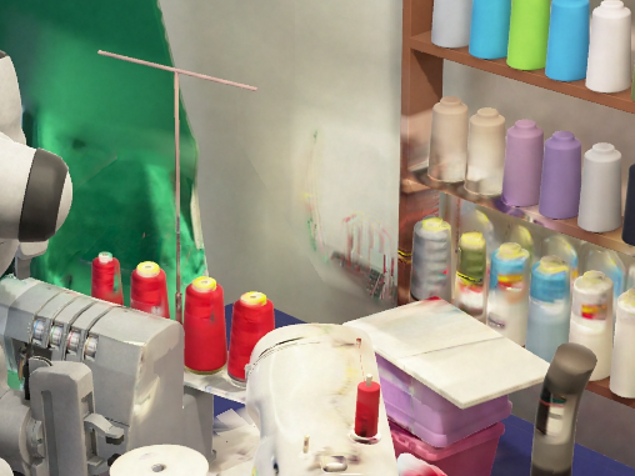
Query: At what distance from the camera does the red thread cone at (201, 310) appear?
A. 2.8 m
B. 1.5 m
C. 5.1 m
Result: A
Query: In this picture, how far from the camera is the white slab at (423, 336)?
A. 4.2 m
B. 2.8 m
Result: B
Query: Is the purple thread cone at (556, 153) more remote from the camera than the spot at pixel (346, 396)?
A. Yes
B. No
Result: A
Query: Work out how far the spot at pixel (113, 316) is from the camera's viewpoint.
A. 4.3 m
B. 6.9 m
C. 2.7 m
D. 1.7 m
Result: C
Query: does the spot at pixel (403, 336) exceed 7 m in distance from the camera
A. Yes
B. No
Result: B
